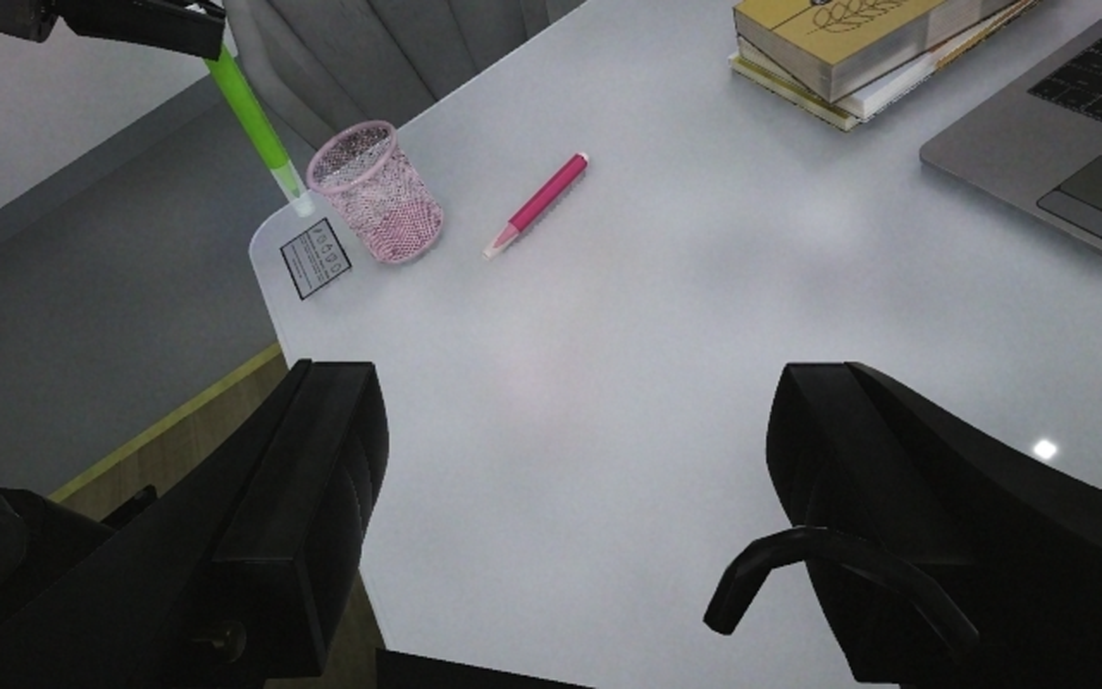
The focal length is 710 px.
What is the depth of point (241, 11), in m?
0.99
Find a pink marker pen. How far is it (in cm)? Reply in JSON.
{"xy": [541, 204], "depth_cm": 60.5}
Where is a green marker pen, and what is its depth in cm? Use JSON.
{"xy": [224, 73], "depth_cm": 39.7}
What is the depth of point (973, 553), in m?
0.07
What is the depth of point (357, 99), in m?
1.12
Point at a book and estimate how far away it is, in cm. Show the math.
Position in the image: (920, 69)
Endpoints: (847, 114), (1017, 15)
Apparent span = √((1017 − 847)² + (114 − 15)²) = 197 px
True span ≈ 14.7 cm
Distance = focal length × true span / apparent span = 710 × 14.7 / 197 = 53.0 cm
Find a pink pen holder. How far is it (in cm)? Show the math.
Position in the image: (405, 242)
Endpoints: (334, 137), (430, 244)
Apparent span = √((430 − 334)² + (244 − 137)²) = 144 px
True span ≈ 12.4 cm
Distance = focal length × true span / apparent span = 710 × 12.4 / 144 = 61.1 cm
